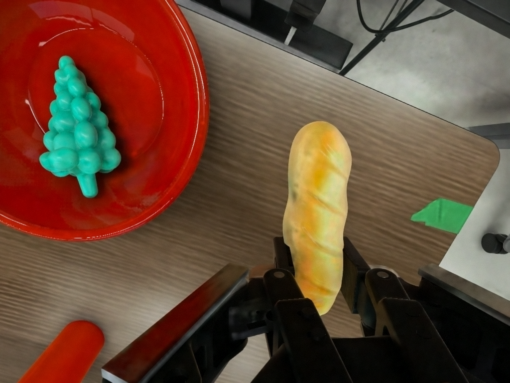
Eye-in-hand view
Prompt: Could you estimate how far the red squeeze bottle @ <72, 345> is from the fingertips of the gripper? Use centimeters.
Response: 19.4 centimeters

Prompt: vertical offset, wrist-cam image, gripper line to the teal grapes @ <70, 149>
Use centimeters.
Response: up 5.2 centimeters

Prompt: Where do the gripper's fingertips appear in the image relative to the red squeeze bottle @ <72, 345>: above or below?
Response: above

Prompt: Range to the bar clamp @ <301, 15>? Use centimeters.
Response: 25.1 centimeters

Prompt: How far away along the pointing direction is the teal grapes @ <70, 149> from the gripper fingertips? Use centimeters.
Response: 2.5 centimeters

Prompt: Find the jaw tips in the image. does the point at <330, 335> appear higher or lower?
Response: lower

